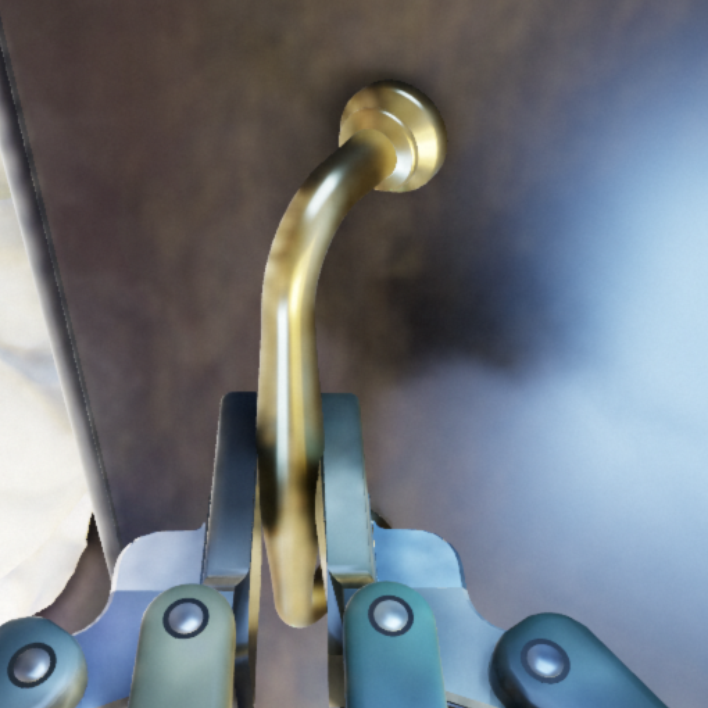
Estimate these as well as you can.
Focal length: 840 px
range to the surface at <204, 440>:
20 centimetres
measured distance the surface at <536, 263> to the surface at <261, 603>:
15 centimetres
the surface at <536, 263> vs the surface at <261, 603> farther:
The surface at <261, 603>
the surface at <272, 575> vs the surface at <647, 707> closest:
The surface at <647, 707>
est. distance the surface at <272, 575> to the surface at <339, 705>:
4 centimetres
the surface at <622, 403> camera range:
13 centimetres
